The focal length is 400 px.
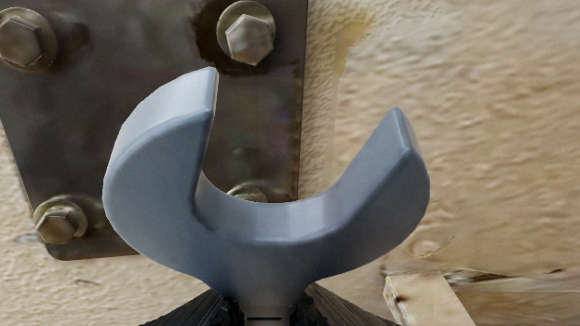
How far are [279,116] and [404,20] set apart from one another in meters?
0.059

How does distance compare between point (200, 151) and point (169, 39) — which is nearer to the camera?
point (200, 151)

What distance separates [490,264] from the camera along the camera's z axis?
8.88 inches

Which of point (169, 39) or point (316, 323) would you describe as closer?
point (316, 323)

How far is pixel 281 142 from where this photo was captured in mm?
161

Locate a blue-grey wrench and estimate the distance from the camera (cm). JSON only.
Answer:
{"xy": [300, 242], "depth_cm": 4.7}

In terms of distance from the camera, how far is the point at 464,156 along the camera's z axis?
0.622ft

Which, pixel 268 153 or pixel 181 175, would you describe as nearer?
pixel 181 175

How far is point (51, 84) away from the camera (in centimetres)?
13.5

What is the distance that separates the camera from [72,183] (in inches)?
6.05

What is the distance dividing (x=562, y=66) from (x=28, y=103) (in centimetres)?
21.2

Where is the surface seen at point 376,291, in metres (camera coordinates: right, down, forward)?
(0.045, 0.069, 0.220)

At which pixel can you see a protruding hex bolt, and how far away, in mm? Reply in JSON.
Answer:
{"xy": [235, 30], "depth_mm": 117}

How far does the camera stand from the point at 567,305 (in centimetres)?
25.5

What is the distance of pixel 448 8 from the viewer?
15.5cm

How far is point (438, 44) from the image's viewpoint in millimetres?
162

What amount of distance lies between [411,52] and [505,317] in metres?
0.182

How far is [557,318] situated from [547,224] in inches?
3.23

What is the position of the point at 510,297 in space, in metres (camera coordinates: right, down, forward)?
(0.127, 0.078, 0.243)
